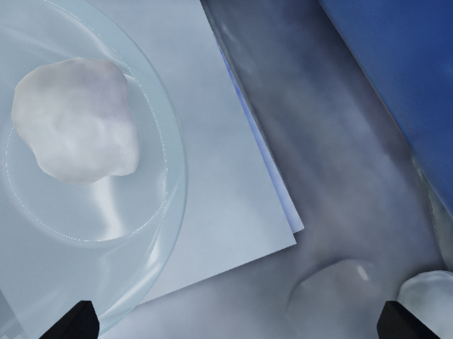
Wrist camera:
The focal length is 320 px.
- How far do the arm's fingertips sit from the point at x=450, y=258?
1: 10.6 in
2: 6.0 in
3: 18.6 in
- 1
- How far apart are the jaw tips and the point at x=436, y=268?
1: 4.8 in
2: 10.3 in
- 2
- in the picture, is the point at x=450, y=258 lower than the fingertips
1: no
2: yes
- 1
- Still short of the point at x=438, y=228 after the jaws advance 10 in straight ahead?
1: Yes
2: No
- 2
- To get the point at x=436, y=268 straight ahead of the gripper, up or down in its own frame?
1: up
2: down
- 2
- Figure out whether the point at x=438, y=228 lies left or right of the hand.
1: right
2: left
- 1
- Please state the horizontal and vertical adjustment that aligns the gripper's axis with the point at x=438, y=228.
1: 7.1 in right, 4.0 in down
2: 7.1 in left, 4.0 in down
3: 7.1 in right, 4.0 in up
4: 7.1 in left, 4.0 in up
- 1
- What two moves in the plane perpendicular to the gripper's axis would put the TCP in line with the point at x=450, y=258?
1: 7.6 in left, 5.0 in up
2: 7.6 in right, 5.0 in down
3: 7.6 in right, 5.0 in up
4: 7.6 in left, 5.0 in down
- 2
